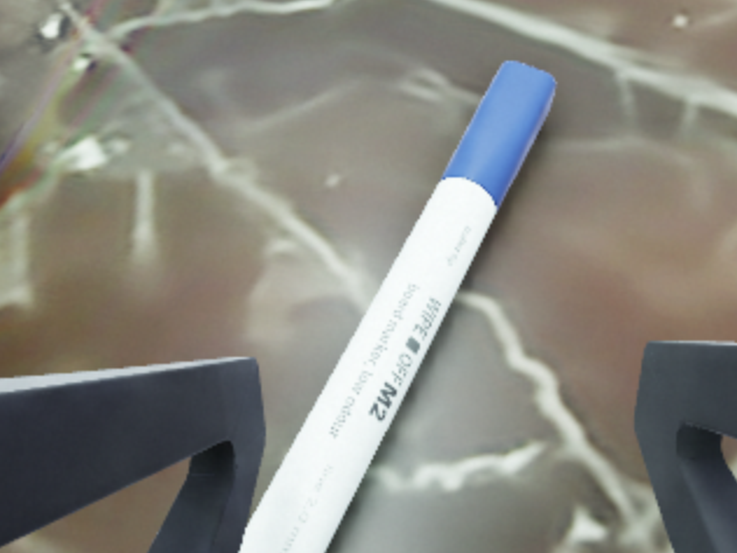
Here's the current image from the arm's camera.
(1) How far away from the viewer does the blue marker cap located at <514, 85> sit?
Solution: About 15.6cm.
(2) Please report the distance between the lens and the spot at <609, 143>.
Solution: 16.6cm or so.
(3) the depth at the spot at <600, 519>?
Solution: That's 12.0cm.
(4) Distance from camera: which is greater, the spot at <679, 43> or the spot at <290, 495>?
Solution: That would be the spot at <679, 43>.
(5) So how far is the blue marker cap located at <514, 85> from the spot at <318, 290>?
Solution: 7.1cm or so.
